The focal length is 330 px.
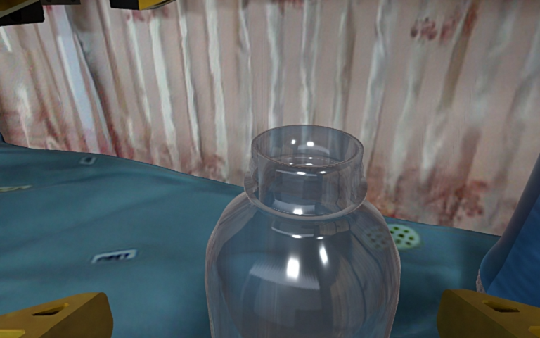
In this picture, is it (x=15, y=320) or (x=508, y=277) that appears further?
(x=508, y=277)

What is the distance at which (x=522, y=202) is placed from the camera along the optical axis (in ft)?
0.50

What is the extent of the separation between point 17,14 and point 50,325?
0.398 feet

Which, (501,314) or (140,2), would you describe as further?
(140,2)

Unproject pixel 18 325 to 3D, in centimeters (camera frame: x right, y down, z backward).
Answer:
(-5.3, 3.3, -7.0)

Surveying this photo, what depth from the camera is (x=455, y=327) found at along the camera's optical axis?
0.08m

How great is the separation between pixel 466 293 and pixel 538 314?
0.047ft

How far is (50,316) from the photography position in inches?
2.91

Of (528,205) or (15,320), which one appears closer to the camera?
(15,320)

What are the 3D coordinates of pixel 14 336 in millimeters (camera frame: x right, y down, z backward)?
(-53, 35, -69)

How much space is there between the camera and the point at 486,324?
0.236ft

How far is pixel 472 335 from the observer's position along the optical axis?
0.08 m

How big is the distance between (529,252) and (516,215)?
2.0 centimetres

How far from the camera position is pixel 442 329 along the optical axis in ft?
0.29

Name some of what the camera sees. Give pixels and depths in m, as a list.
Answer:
- small clear plastic bottle (331,255): 0.069 m

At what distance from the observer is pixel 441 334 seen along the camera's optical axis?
0.296ft

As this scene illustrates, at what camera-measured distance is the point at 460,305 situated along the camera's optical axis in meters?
0.08
